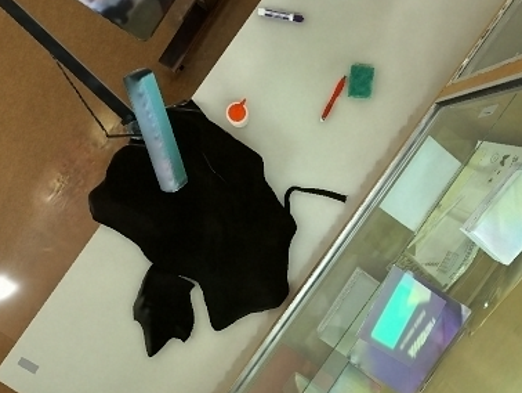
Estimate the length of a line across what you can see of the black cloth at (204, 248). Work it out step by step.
True size ≈ 56.0 cm
Edge pixels: (99, 184), (284, 298)
Size in pixels = √((284 - 99)² + (298 - 184)²) = 217 px
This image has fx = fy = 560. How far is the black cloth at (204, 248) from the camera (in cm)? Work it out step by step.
Depth = focal length · true size / size in pixels = 560 · 56.0 / 217 = 144.5 cm
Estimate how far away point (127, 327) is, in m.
1.47
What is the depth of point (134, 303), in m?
1.45
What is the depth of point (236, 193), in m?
1.43
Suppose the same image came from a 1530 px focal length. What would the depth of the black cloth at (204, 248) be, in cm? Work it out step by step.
Depth = focal length · true size / size in pixels = 1530 · 56.0 / 217 = 394.8 cm
